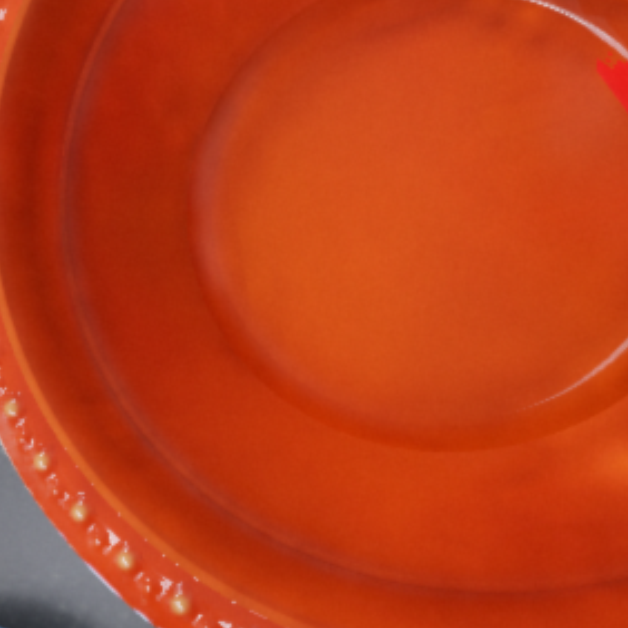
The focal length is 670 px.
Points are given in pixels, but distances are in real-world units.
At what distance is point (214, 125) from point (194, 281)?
38 millimetres

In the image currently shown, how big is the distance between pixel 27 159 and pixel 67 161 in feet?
0.04

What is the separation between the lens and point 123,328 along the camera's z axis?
133 mm

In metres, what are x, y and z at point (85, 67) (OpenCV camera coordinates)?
(-0.048, -0.052, 0.133)

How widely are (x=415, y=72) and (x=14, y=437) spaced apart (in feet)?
0.38

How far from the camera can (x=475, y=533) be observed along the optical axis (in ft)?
0.40

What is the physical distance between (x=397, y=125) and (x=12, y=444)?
106 millimetres

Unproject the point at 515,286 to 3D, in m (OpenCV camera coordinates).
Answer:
(0.039, -0.006, 0.149)

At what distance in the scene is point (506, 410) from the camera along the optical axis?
0.15 meters

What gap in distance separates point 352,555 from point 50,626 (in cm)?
9.0

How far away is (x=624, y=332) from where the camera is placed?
145mm

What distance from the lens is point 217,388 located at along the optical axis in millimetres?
140

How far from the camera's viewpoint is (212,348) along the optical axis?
5.77 inches

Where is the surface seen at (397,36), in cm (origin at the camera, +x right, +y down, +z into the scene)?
(1.7, -6.3, 15.7)

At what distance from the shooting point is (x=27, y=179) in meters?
0.12

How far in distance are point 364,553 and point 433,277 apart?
0.06m

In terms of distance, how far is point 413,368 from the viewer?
0.15 meters

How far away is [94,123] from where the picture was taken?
136mm
